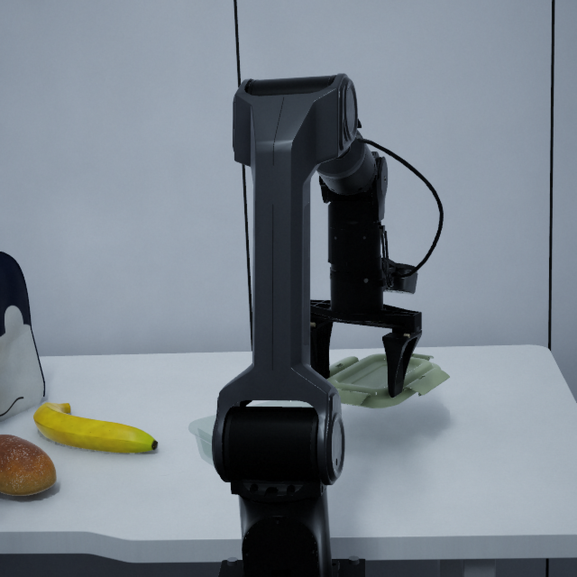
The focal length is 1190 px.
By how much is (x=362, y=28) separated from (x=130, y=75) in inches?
12.90

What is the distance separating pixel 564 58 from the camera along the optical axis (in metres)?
1.613

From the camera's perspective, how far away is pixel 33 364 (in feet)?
4.978

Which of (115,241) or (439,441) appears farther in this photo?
(115,241)

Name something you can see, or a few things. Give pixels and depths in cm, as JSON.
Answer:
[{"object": "yellow banana", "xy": [108, 440], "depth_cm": 133.5}]

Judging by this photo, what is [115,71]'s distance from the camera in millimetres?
1654

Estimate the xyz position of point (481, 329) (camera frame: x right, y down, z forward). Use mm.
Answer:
(278, 59, 1710)

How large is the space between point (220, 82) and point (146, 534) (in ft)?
2.395

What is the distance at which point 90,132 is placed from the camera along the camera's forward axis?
1.676 m

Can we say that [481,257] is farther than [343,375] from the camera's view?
Yes

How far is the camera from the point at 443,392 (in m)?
1.505

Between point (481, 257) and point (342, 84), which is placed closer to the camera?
point (342, 84)

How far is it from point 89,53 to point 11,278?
0.365m

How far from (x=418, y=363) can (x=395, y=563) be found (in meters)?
0.530

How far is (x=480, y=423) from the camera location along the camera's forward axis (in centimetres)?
139.2

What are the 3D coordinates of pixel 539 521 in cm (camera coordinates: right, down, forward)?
(23.8, 22.1, 112.9)

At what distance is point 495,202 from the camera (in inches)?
65.56

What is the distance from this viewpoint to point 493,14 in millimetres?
1605
